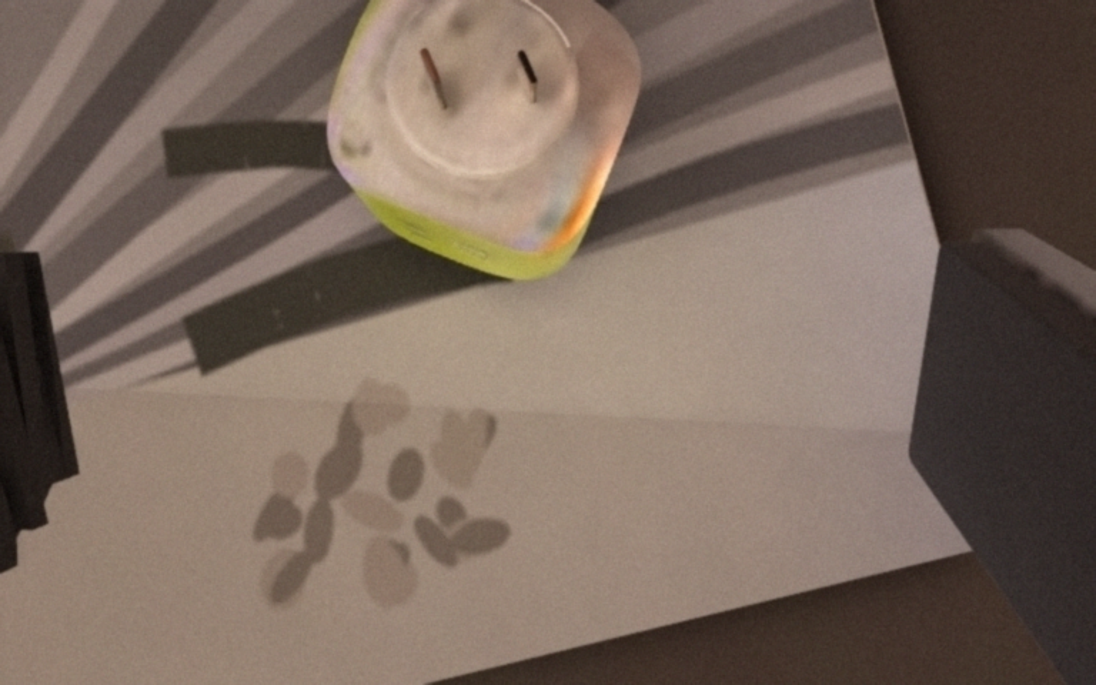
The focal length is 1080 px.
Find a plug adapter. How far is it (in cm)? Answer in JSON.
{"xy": [424, 107], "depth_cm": 20.0}
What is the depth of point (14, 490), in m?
0.076
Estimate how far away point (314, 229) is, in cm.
27.6
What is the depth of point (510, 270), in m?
0.248
